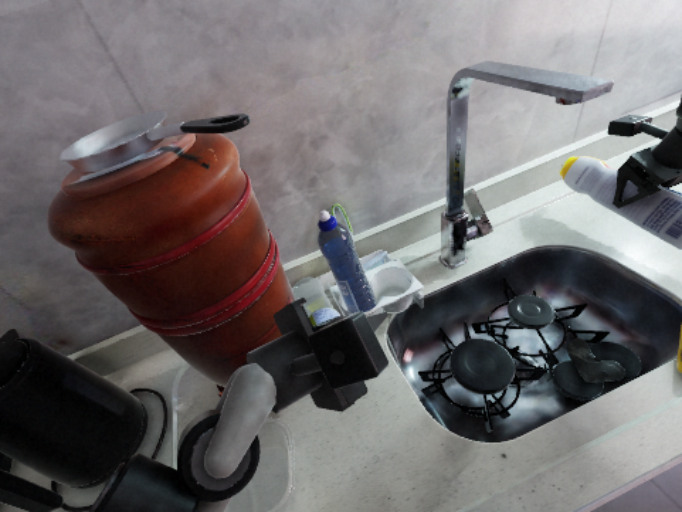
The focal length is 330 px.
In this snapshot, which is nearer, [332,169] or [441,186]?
[332,169]

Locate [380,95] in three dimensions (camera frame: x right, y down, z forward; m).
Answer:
(0.064, -0.269, 0.597)

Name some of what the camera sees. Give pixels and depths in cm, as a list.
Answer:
- black appliance (30, 414): 39.5 cm
- chrome tap (540, 80): 36.4 cm
- burner cap (613, 351): 62.3 cm

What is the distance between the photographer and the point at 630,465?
1.301ft

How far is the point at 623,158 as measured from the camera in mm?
875

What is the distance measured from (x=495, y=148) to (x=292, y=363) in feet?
2.272

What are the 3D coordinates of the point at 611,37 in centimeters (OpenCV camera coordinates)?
(52.1, -41.8, 71.6)

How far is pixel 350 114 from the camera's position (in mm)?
593

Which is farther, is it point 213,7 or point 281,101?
point 281,101

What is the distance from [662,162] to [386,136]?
43.5 centimetres

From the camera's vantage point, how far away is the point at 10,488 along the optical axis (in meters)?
0.352

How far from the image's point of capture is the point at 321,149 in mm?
605

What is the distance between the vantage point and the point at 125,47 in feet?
1.423

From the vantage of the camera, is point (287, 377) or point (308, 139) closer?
point (287, 377)

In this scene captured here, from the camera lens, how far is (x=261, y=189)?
601 mm

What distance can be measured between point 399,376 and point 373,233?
311 millimetres

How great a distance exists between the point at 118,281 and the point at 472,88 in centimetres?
66.3

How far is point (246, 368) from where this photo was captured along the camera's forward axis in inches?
10.05
